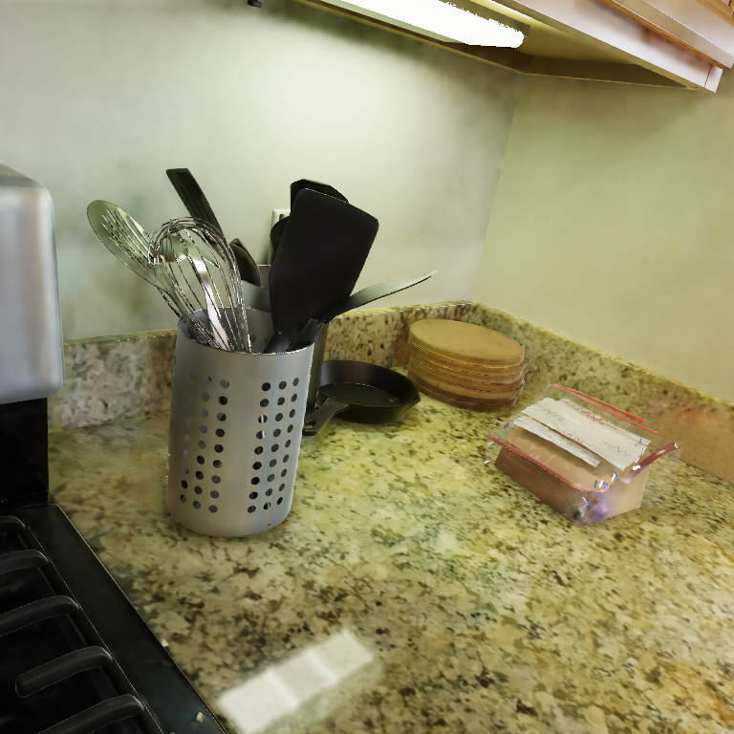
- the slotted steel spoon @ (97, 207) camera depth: 529 mm.
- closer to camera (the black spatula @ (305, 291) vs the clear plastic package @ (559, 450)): The black spatula.
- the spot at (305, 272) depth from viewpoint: 582 mm.
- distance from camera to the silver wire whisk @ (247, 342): 582 mm.
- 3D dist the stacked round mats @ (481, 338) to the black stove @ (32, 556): 704 mm.
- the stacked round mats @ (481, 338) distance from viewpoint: 1016 mm.
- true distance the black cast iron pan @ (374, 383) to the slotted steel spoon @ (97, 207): 511 mm.
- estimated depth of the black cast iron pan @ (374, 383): 959 mm.
